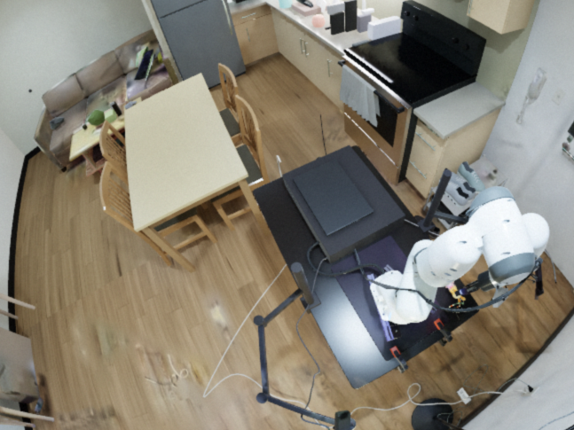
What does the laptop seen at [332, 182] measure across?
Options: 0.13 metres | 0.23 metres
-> 0.23 metres
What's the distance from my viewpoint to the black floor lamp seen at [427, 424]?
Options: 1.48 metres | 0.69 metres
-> 1.48 metres
